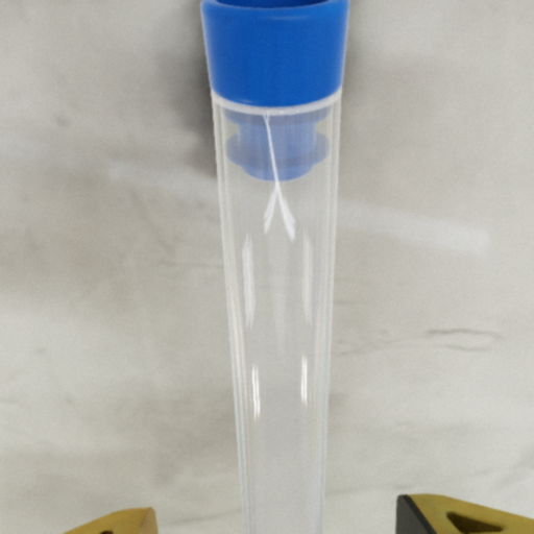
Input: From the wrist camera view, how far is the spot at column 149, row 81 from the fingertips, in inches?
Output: I'd put it at 2.6 in.
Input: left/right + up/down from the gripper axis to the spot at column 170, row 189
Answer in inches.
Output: It's 0.6 in left and 1.9 in up in the gripper's frame.
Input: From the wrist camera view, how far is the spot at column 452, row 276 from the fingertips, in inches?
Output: I'd put it at 1.8 in.
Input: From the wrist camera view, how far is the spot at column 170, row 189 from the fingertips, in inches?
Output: I'd put it at 2.1 in.
